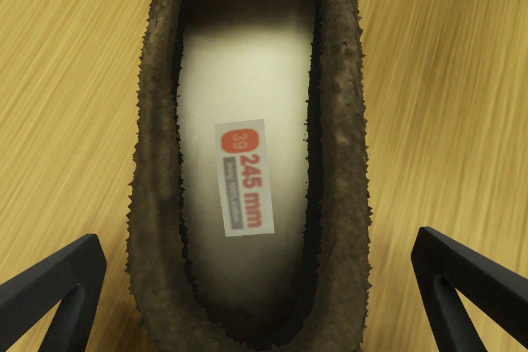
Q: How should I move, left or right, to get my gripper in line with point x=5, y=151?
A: That's left.
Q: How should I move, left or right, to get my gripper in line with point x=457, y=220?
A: That's right.
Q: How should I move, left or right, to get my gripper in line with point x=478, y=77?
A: That's right.
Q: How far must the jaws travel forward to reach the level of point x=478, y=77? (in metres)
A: 0.099m along the approach axis.
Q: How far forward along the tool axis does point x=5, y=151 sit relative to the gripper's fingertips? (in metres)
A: 0.069m from the fingertips.
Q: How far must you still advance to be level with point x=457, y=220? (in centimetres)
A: 4.1cm forward.
